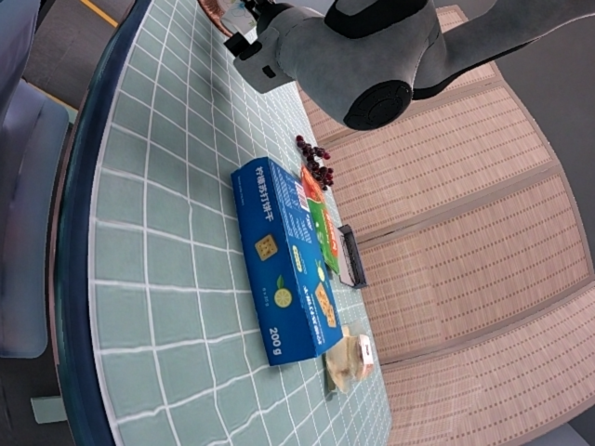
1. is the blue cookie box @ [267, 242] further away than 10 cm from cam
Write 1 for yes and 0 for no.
1
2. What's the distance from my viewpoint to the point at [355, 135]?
113.5 cm
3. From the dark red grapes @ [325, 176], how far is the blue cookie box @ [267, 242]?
42.1 cm
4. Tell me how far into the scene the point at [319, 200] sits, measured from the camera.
51.2 cm
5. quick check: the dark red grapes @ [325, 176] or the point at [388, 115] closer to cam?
the point at [388, 115]
